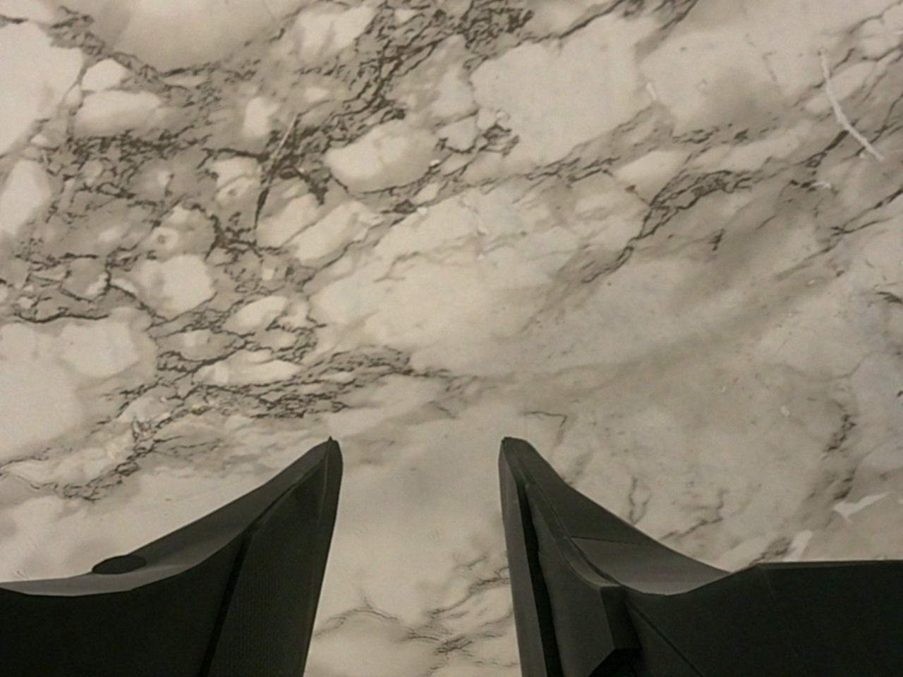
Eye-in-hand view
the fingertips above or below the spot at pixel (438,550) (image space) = Above.
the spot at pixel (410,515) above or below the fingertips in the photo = Below.
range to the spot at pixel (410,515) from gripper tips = 8.6 cm.
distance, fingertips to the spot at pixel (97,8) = 20.1 cm.
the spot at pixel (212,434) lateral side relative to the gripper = Left.
